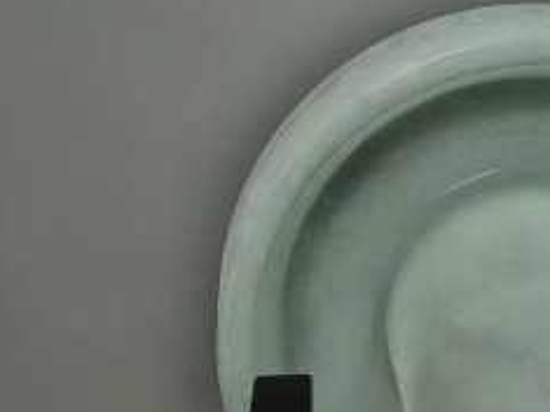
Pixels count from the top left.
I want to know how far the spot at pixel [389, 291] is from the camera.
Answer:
211 mm
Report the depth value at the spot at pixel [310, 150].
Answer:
191 mm
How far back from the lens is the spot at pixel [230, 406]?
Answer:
202 mm
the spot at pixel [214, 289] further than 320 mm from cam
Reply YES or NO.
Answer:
NO
